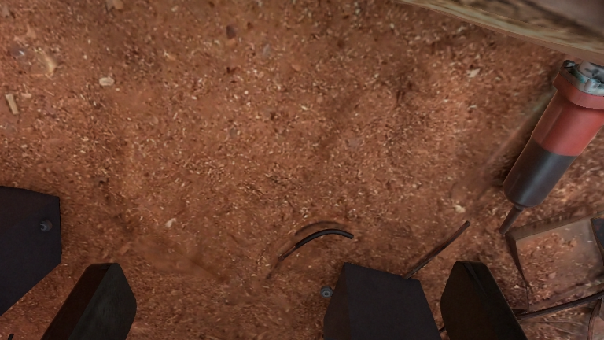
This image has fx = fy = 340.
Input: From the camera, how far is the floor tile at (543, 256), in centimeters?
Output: 52 centimeters
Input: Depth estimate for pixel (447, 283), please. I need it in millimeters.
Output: 91 millimeters
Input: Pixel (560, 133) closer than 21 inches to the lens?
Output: yep
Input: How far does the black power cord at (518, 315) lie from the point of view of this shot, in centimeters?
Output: 56 centimeters
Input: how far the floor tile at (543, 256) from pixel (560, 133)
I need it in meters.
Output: 0.23 meters
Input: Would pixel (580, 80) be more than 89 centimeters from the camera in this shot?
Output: nope
